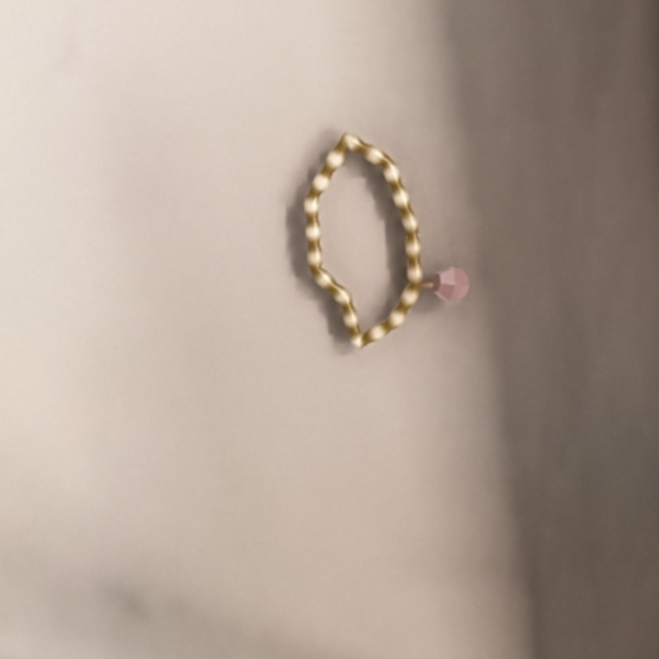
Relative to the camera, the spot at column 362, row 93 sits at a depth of 8.8 cm.
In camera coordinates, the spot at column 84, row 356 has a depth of 9.6 cm.
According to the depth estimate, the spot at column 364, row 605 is 10.3 cm from the camera.
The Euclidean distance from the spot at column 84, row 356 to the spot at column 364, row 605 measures 3.9 cm.
